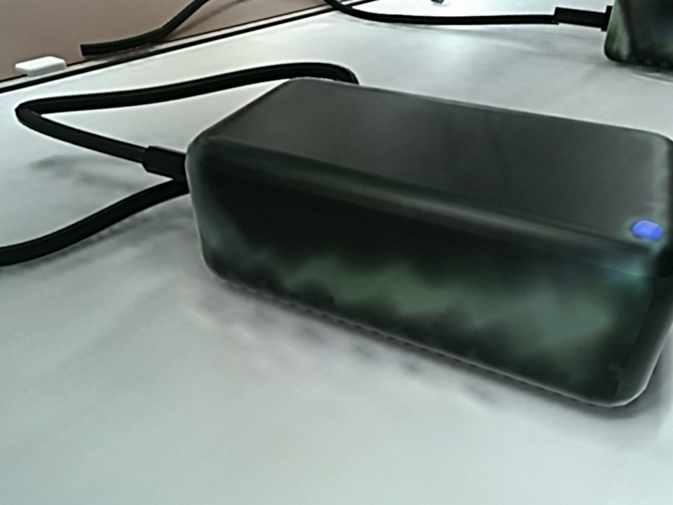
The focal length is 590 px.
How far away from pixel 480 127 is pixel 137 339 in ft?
0.246

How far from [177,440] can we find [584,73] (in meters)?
0.211

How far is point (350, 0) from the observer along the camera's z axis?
0.325m

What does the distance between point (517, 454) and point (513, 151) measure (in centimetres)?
5.0

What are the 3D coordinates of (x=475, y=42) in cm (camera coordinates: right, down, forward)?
(6.4, -9.6, 26.3)

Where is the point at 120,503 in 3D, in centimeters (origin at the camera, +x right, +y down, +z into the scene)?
(-3.0, 3.5, 8.4)

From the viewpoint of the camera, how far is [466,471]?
8.6 cm

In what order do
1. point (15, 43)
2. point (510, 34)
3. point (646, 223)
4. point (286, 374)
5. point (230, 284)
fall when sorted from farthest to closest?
point (510, 34) > point (15, 43) > point (230, 284) > point (286, 374) > point (646, 223)

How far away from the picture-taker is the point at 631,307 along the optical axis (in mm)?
79

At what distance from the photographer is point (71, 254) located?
0.133 m

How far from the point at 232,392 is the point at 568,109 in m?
0.157

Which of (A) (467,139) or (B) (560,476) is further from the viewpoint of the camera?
(A) (467,139)

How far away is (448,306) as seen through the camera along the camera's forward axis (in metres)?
0.094

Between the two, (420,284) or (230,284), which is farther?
(230,284)

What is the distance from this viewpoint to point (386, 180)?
93 millimetres

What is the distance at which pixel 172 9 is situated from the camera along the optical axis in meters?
0.302

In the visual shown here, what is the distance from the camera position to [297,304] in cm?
11.2
